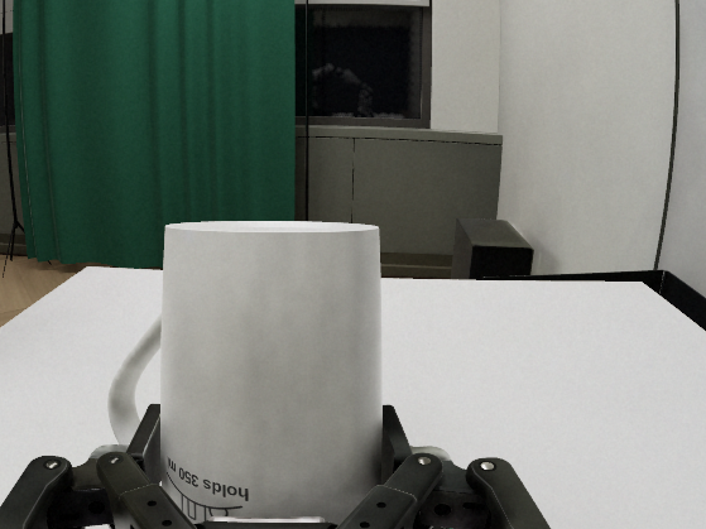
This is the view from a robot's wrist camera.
How much distance separates the camera from point (0,407)? Give it in cm. A rough figure will do. Answer in a sentence.

That's 34 cm.

Point (164,311) is how far from the camera? Give it in cm. A rough figure will do. Answer in a sentence.

I'd estimate 15 cm.

Say the depth of point (681,1). Give it in cm. A rough figure will do. Answer in a sentence.

Point (681,1) sits about 90 cm away.

Find the distance between point (595,232) and the camera. Give it in cm. A rough figure will do. Tell me briefly.

Roughly 148 cm from the viewpoint.

distance camera point (130,313)
Give it in cm. A rough figure will do. Tell me briefly.

Close to 54 cm.

Find the depth of point (555,188). Give it in cm. A rough figure will do. Tell me briefly.

Depth: 184 cm.

From the camera, how far is point (562,61)? Give it in cm. A rough figure will do. Tell me briefly.

Roughly 169 cm.

